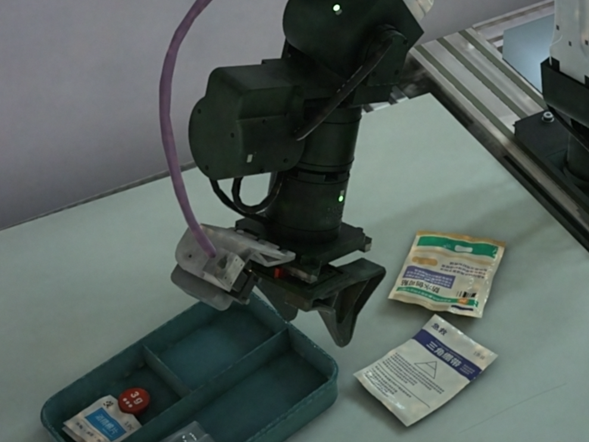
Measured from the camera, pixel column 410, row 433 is 943mm away.
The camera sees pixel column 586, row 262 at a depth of 1065mm.
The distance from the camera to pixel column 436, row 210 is 1136mm.
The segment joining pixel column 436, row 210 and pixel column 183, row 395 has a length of 320mm.
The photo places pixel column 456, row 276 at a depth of 1055mm.
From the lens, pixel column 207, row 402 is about 980mm away.
